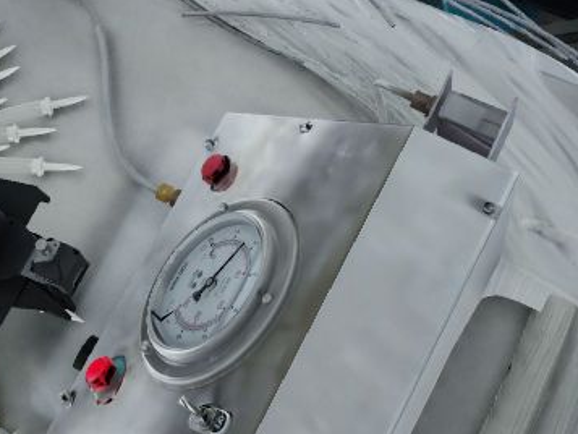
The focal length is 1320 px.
- Range to the metal pressure tester at pixel (344, 319)? Measure in mm. Answer in a sentence.
- The distance from the camera to the metal pressure tester at pixel (344, 319) is 749 mm.
- Distance from camera: which is greater, the point at (143, 429) or the loose tubing at pixel (255, 13)? Answer in a sentence.
- From the camera's viewpoint, the farther of the point at (143, 429) and the loose tubing at pixel (255, 13) is the loose tubing at pixel (255, 13).
- how far away is the loose tubing at pixel (255, 13) from the point at (133, 206)
Measure in mm. Answer in a sentence.
- Measured in 3D, the distance from the point at (133, 206) to the loose tubing at pixel (255, 13) is 179 mm.
- How far back from the lens is the point at (229, 287)? Measure in mm. Tell me briefly.
- The point at (229, 287) sits 813 mm from the camera.
